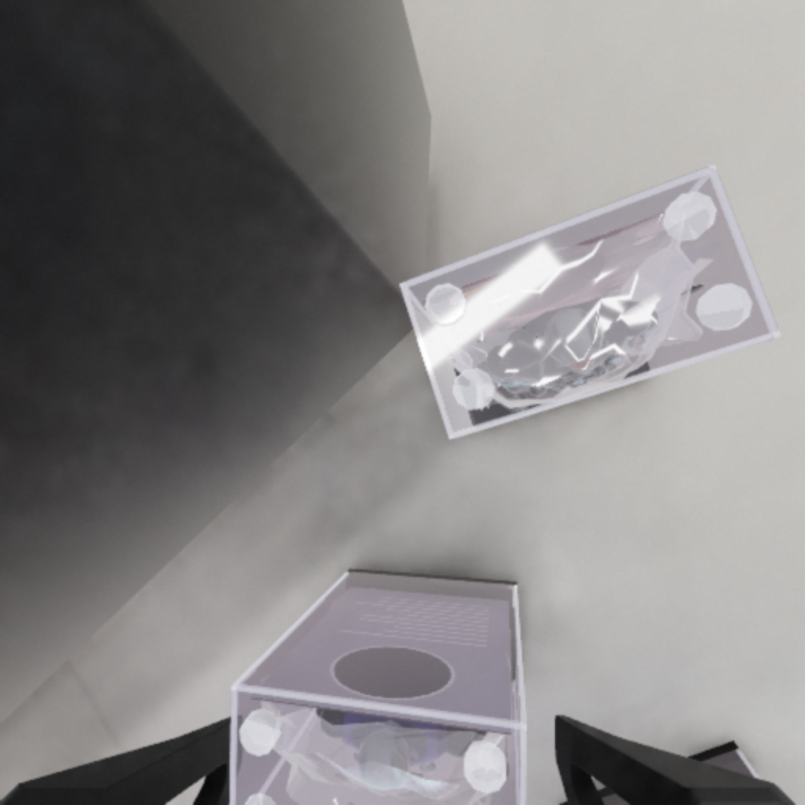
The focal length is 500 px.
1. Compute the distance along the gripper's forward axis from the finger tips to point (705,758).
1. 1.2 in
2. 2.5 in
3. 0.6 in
2. 2.5 in
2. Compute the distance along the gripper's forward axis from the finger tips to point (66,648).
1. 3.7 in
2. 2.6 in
2. 2.6 in
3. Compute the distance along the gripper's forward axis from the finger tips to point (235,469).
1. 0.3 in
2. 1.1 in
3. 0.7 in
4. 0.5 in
2. 1.1 in
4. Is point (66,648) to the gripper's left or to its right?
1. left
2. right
1. left
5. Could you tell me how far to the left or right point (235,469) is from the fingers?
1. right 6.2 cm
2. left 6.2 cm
2. left 6.2 cm
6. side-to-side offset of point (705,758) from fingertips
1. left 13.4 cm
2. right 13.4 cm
2. right 13.4 cm
